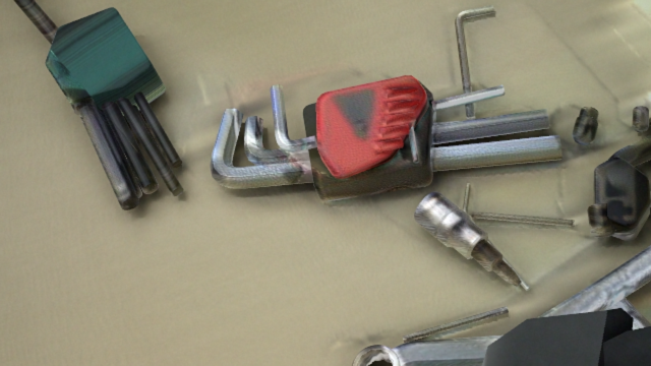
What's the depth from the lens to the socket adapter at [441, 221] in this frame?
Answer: about 40 cm
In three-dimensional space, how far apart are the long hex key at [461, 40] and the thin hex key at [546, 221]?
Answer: about 12 cm
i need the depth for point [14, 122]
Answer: about 51 cm
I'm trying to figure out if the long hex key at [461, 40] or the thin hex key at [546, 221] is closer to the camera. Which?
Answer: the thin hex key
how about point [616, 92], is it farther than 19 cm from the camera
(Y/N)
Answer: Y
